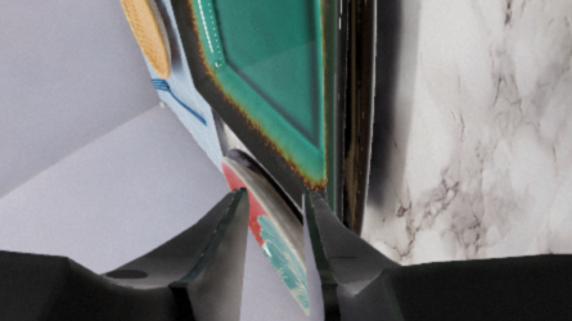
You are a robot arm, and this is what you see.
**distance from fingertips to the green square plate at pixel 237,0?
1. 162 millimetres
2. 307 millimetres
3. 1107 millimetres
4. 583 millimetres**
1. 162 millimetres

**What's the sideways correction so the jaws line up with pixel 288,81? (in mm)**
7 millimetres to the right

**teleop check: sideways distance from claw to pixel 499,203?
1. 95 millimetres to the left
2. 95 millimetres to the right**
2. 95 millimetres to the right

